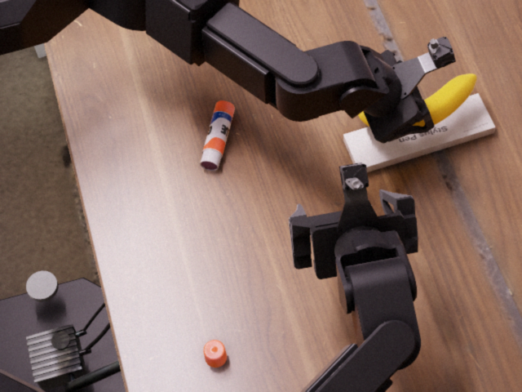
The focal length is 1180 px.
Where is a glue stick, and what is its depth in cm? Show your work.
Pixel: (225, 114)
Edges: (208, 169), (227, 101)
Span in the image = √((227 − 208)² + (169 − 101)²) = 71 px
Real span ≈ 9.9 cm
Distance = focal length × real span ÷ span in the image = 1180 × 9.9 ÷ 71 = 164.5 cm
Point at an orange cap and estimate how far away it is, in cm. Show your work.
Pixel: (218, 349)
Edges: (212, 339), (217, 367)
Span in the image = √((217 − 212)² + (367 − 339)²) = 28 px
Real span ≈ 3.5 cm
Distance = focal length × real span ÷ span in the image = 1180 × 3.5 ÷ 28 = 147.5 cm
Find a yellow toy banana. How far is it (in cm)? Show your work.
Pixel: (466, 83)
Edges: (444, 85), (460, 106)
Span in the image = √((460 − 444)² + (106 − 85)²) = 26 px
Real span ≈ 3.3 cm
Distance = focal length × real span ÷ span in the image = 1180 × 3.3 ÷ 26 = 149.8 cm
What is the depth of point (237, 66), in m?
1.384
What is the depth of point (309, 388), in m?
1.172
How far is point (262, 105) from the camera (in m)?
1.609
